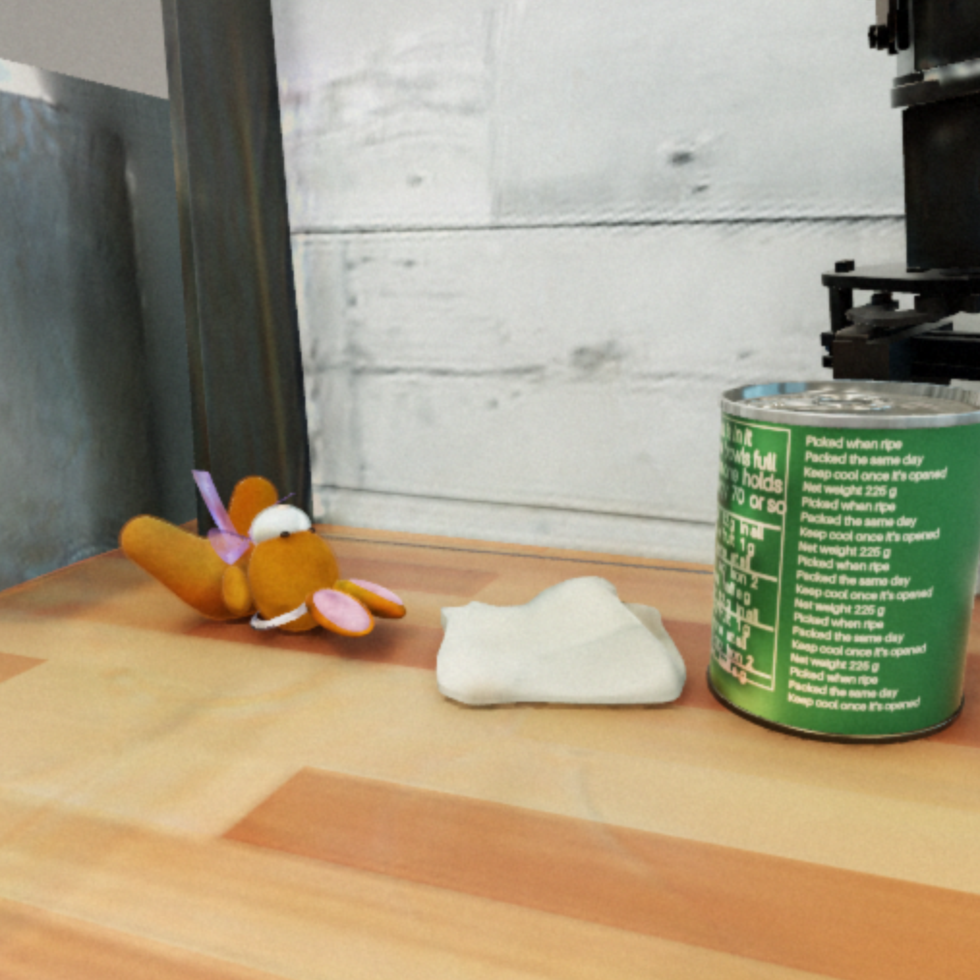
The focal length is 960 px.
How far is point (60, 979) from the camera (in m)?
0.155
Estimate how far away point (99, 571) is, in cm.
36.7
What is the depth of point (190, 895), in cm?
17.5
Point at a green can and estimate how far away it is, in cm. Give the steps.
Location: (801, 571)
Edges: (846, 744), (860, 415)
Apparent size = sqrt((860 - 846)^2 + (744 - 415)^2) = 329 px
Actual size ≈ 7.7 cm
Depth = focal length * actual size / apparent size = 960 * 7.7 / 329 = 22.5 cm
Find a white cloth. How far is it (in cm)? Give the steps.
Location: (559, 627)
Edges: (442, 640), (672, 640)
Apparent size = 672 - 442 = 230 px
Actual size ≈ 6.6 cm
Depth = focal length * actual size / apparent size = 960 * 6.6 / 230 = 27.5 cm
